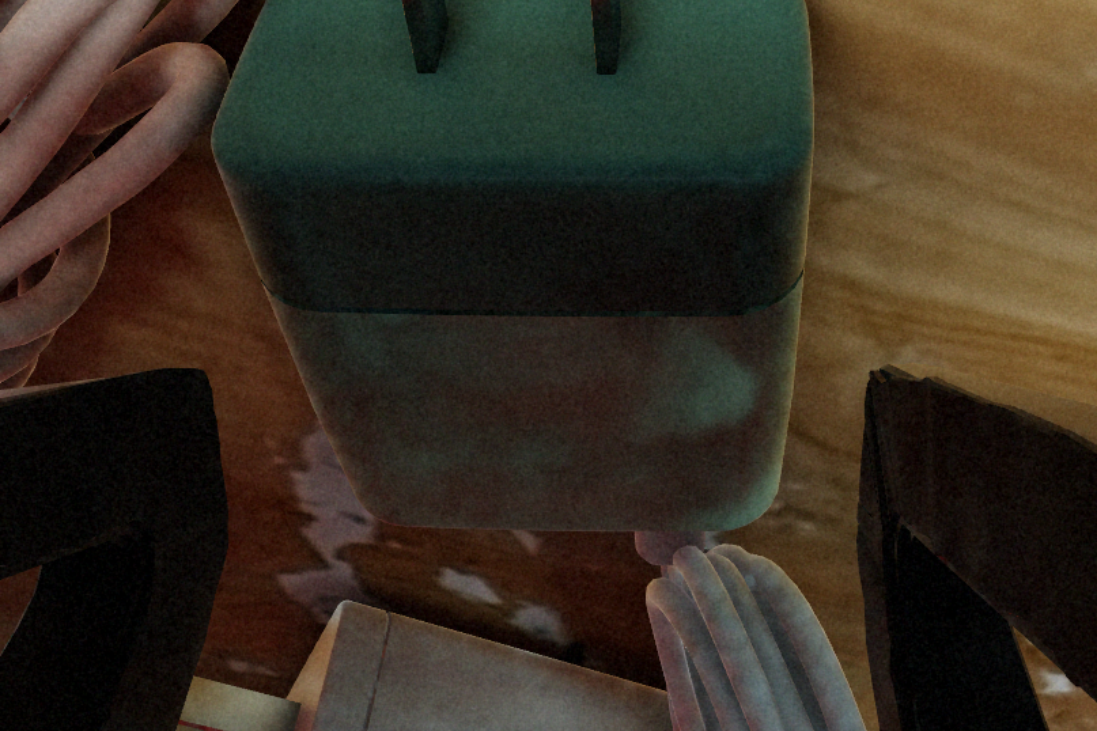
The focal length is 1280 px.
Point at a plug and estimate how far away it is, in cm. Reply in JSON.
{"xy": [624, 167], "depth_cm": 8.4}
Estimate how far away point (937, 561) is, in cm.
8.6
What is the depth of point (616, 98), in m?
0.09
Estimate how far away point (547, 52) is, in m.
0.09
